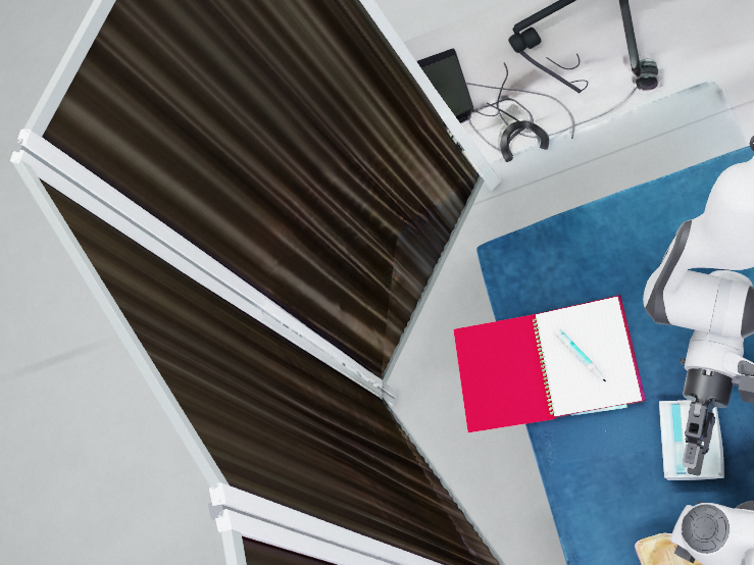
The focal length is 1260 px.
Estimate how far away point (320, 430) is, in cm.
232.2
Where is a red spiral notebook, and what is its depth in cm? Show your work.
Location: (521, 381)
Opposite edges: (461, 384), (633, 349)
Size in the image = sqrt((633 - 461)**2 + (384 - 349)**2) = 176 px
Real size ~ 33.4 cm
Distance from the camera = focal length * real size / size in the image = 1260 * 33.4 / 176 = 239.1 cm
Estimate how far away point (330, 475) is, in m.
2.111
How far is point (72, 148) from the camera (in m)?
1.977
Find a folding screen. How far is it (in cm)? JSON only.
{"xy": [188, 105], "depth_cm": 218.7}
